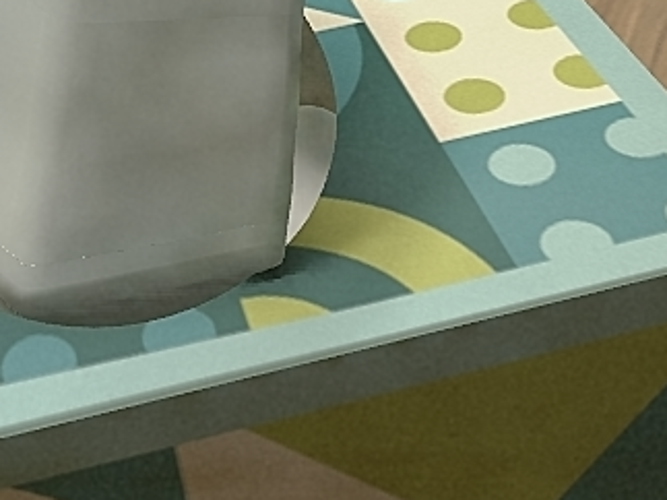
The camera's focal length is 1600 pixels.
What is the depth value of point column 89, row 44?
approx. 0.13 metres
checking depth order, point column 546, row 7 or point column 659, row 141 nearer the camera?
point column 659, row 141
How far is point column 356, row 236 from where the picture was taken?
approx. 0.14 metres
